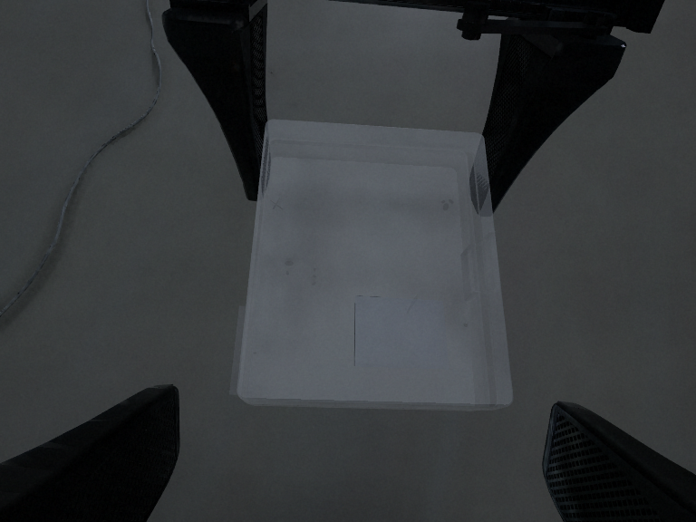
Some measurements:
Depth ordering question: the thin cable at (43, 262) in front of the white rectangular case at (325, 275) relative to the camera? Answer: no
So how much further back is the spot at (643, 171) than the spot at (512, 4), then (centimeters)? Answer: 17.2 cm
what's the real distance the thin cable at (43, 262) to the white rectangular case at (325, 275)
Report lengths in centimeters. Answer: 18.7 cm
